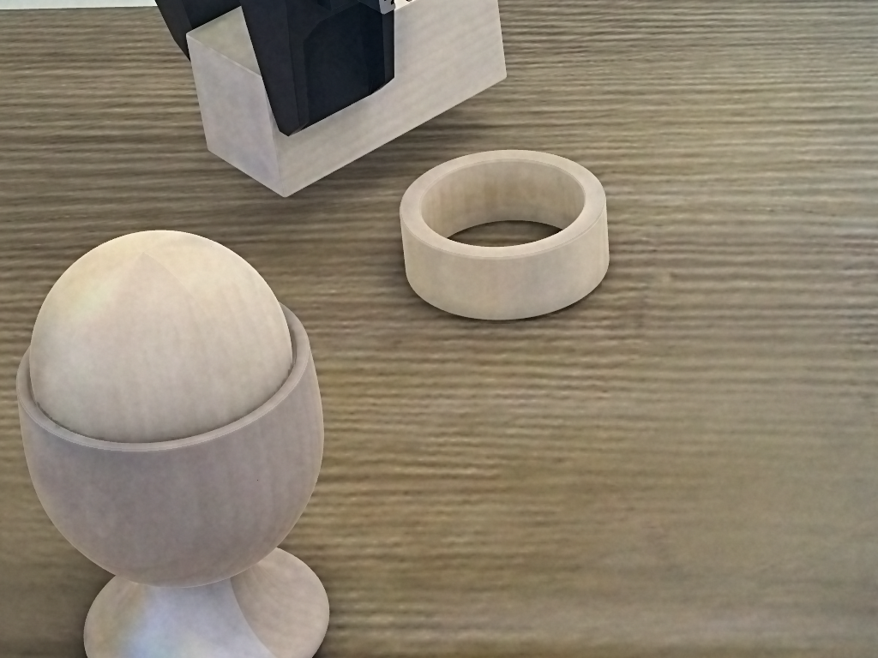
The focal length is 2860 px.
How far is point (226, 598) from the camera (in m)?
0.484
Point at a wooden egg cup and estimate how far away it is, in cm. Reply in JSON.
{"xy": [192, 493], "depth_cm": 45.1}
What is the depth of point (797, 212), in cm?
59.4
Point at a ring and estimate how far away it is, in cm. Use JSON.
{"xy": [584, 260], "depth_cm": 56.9}
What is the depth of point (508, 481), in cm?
52.7
